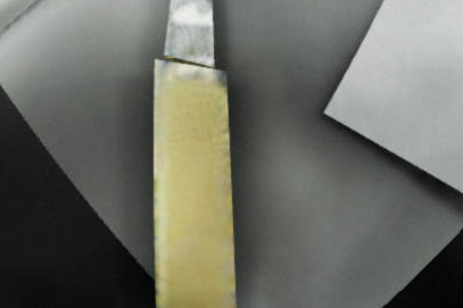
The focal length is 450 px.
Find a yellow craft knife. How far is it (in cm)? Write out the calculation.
Pixel: (178, 190)
Opposite edges: (153, 213), (232, 210)
Apparent span = √((232 - 153)² + (213 - 210)²) = 79 px
Physical span ≈ 1.6 cm
Distance from the camera = focal length · physical span / apparent span = 450 · 1.6 / 79 = 9.1 cm
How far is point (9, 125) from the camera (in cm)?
10.4
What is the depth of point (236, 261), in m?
0.101
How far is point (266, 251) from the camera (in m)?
0.101
